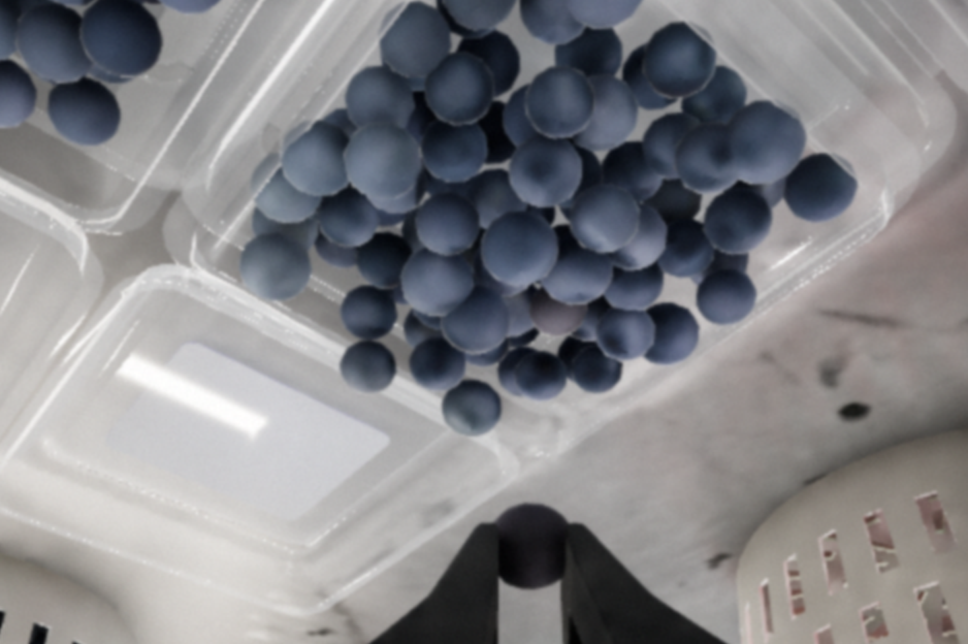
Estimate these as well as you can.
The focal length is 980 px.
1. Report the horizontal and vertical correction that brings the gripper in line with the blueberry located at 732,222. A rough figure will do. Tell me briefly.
Approximately 4 cm to the right and 3 cm up.
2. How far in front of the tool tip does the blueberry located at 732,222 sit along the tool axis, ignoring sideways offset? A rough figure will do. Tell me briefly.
Looks like 7 cm.
